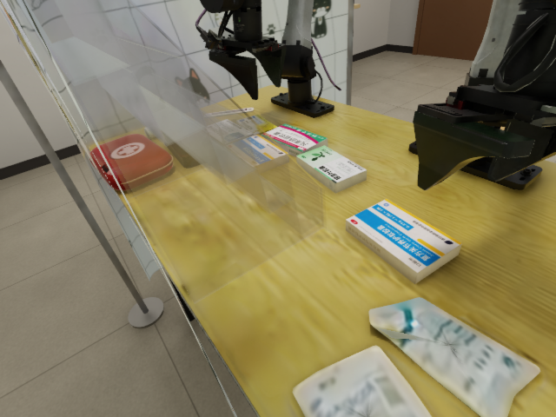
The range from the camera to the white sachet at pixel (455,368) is 28.2 cm.
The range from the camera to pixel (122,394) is 103.5 cm.
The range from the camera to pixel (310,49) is 77.8 cm.
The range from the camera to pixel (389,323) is 31.8 cm.
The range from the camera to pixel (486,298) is 34.3 cm.
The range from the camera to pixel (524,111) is 23.0 cm.
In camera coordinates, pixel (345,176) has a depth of 52.8 cm.
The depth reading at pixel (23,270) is 157.0 cm.
